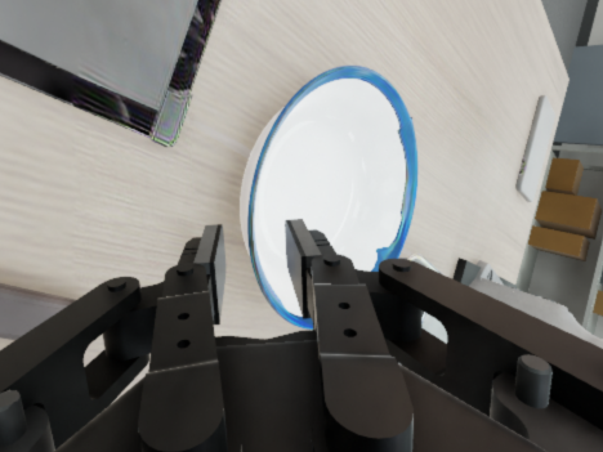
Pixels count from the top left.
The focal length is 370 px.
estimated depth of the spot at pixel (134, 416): 6.5cm.
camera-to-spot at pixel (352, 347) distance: 7.4cm.
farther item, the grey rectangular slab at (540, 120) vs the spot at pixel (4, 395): The grey rectangular slab at (540, 120).
